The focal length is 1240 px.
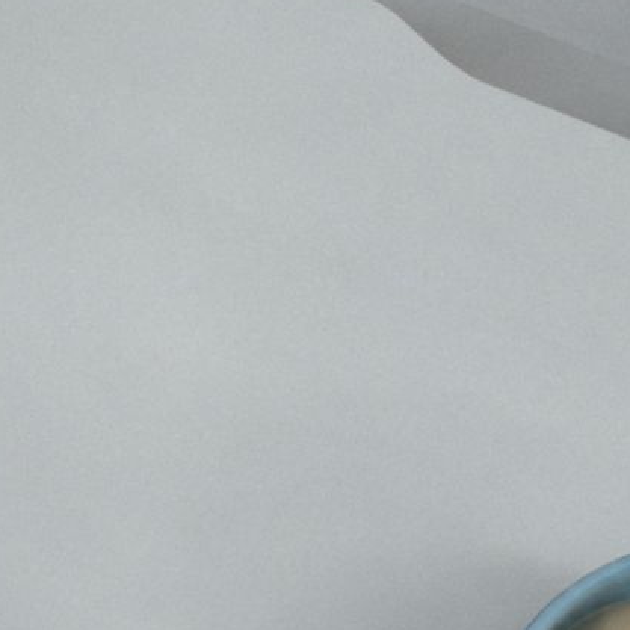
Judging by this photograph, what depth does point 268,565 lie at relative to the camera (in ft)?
1.115

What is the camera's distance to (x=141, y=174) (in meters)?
0.426

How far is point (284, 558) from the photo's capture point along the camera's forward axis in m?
0.343

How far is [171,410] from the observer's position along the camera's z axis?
36.6cm

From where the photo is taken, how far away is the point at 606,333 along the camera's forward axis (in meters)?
0.427

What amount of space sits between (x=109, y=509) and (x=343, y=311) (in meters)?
0.109

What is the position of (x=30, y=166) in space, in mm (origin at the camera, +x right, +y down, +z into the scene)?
(-95, -49, 417)

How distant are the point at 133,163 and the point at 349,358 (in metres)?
0.104

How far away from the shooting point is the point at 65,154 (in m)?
0.424

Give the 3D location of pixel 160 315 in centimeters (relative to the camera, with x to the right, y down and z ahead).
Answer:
(-4.8, 0.0, 38.9)

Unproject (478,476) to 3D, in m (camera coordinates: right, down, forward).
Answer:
(0.049, 0.049, 0.376)

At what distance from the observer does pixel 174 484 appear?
0.350 metres

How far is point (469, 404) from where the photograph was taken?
15.49 inches

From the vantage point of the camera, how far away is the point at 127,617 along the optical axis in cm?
32.0
